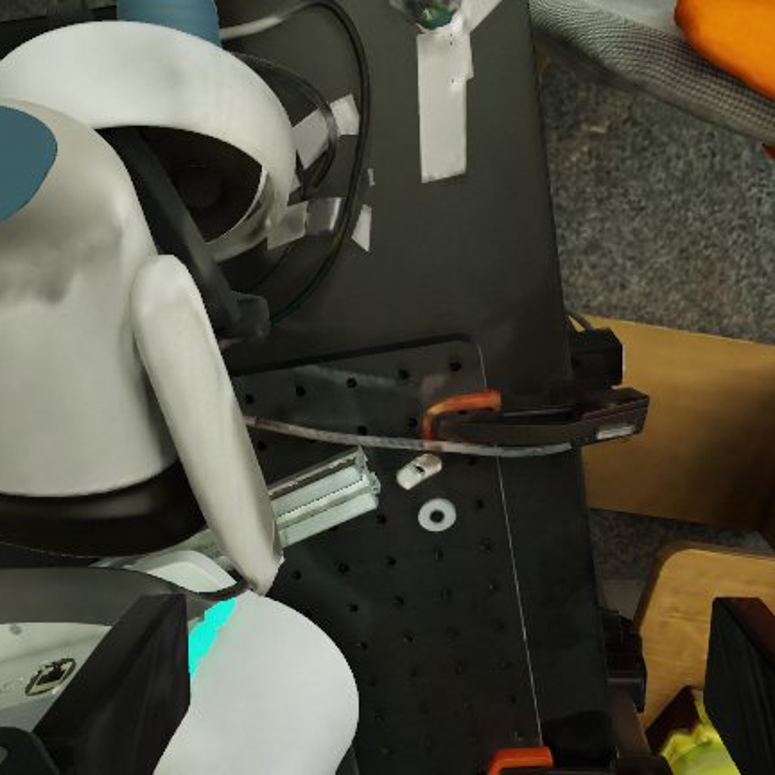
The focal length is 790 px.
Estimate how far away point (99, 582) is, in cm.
28.2
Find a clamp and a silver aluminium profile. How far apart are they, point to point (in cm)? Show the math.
Clamp: pixel (585, 420), depth: about 36.0 cm
Silver aluminium profile: pixel (356, 488), depth: about 38.5 cm
Difference across the image: about 11.2 cm
Depth difference = 38.5 - 36.0 = 2.5 cm
Distance = sqrt(difference across the image^2 + depth difference^2) = sqrt(11.2^2 + 2.5^2) = 11.5 cm
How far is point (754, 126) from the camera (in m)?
0.33
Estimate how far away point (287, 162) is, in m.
0.26
